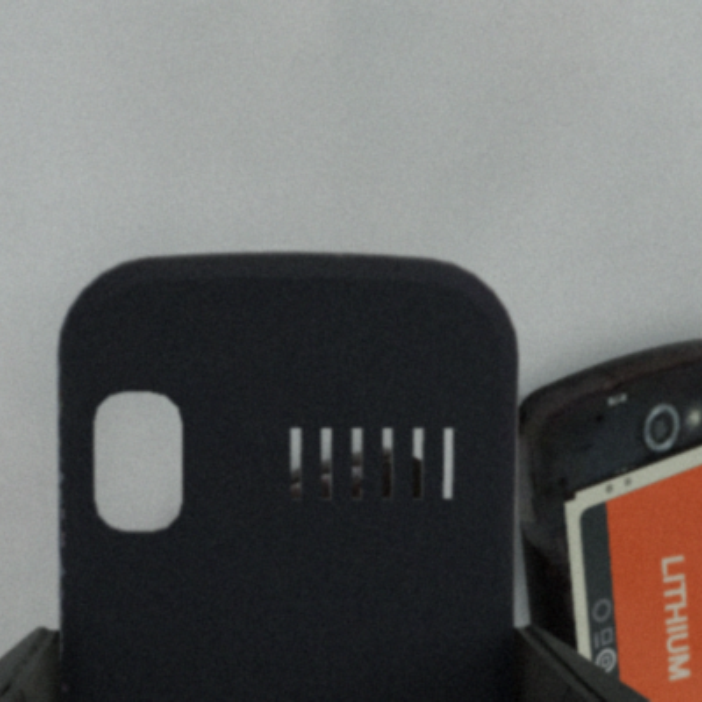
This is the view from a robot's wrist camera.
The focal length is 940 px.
Looking down the gripper's axis, the fingertips are behind the black open back phone located at <646, 425> by 0.093 m.
Aligning the TCP with the black open back phone located at <646, 425> requires a shift to the right.
